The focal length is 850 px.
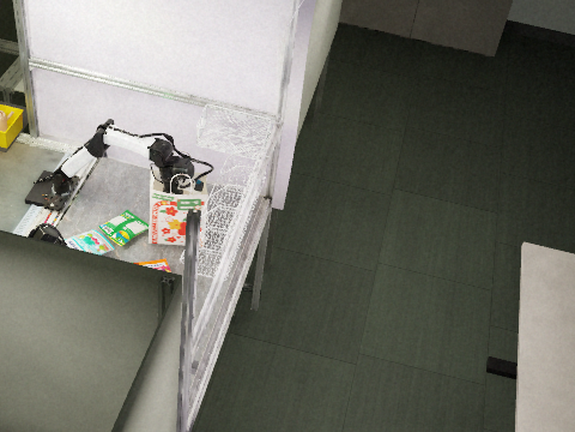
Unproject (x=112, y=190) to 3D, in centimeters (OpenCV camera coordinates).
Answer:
(-70.6, -10.4, 345.0)

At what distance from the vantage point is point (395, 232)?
14.958 ft

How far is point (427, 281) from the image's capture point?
4.327 metres

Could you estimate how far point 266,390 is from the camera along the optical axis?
12.307 feet

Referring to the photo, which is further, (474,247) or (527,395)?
(474,247)

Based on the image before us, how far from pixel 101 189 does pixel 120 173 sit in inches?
4.73

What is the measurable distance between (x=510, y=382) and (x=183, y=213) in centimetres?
179.9

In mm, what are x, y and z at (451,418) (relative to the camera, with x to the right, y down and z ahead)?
(723, 892, 3753)

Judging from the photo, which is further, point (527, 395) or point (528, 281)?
point (528, 281)

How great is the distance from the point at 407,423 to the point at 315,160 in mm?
1751

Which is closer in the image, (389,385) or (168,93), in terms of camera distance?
(168,93)

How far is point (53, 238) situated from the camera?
113.91 inches

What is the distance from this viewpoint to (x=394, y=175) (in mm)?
4892

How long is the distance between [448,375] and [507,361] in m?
0.294

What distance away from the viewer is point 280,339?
396.3 centimetres

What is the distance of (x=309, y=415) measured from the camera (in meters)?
3.683

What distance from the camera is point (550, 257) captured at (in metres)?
3.500
